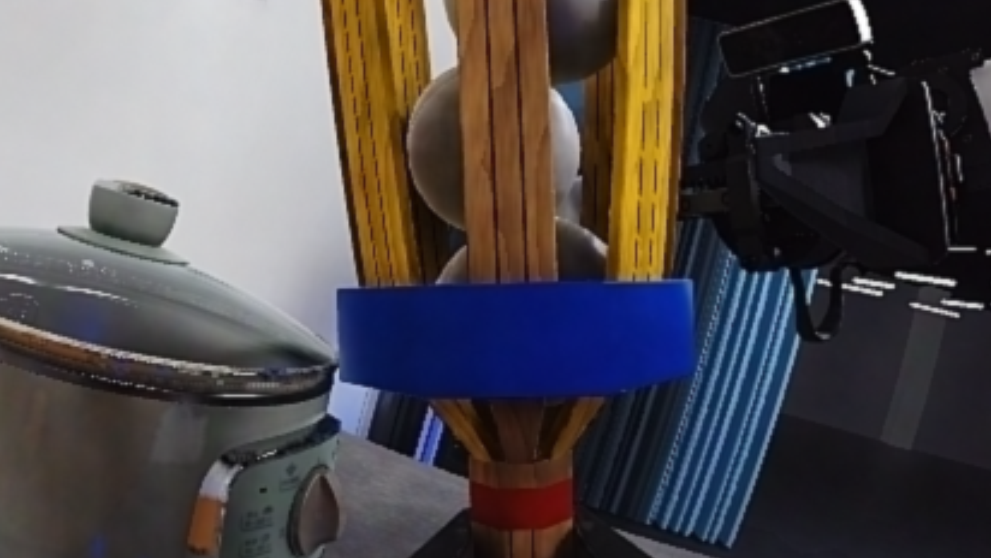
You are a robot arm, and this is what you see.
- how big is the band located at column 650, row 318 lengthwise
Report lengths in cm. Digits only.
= 5.9
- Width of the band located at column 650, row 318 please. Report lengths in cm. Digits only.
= 1.6
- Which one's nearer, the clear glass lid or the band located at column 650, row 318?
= band
